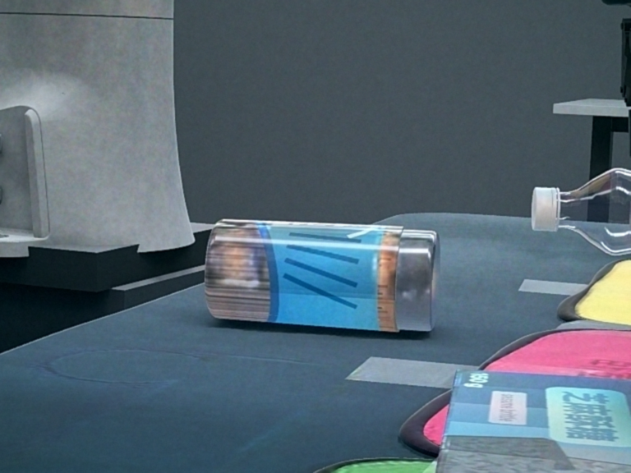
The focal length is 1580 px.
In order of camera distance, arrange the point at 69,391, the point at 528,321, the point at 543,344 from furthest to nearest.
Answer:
the point at 528,321 > the point at 543,344 > the point at 69,391

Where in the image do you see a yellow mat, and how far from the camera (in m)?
(591,310), 0.868 m

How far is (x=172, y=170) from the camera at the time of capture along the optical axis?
0.98 metres

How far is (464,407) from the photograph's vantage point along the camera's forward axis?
42.0cm

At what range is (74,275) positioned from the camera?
35.75 inches

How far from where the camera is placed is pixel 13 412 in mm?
599

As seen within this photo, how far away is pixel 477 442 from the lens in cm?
38.4

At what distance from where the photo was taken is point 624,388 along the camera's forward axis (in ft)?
1.49

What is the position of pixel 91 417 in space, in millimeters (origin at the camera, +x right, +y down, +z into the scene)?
(-84, 68, 596)

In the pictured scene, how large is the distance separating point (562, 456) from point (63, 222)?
595 millimetres

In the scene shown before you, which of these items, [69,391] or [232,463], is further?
[69,391]

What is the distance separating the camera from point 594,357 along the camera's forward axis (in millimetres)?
733

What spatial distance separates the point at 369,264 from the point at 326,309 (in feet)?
0.10

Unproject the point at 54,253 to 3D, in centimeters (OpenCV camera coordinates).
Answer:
(-15.0, 1.0, 91.2)

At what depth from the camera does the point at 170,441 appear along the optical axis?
1.852ft

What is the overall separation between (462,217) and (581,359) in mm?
639

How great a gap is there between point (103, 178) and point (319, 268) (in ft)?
0.70

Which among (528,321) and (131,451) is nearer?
(131,451)
